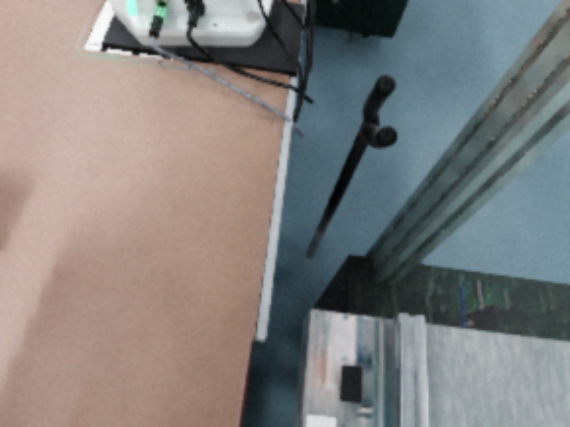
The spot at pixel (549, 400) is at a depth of 0.555 metres.
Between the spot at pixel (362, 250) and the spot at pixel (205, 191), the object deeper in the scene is the spot at pixel (362, 250).
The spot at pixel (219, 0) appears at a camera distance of 0.560 metres.
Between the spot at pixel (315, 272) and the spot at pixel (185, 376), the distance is 0.866 metres.
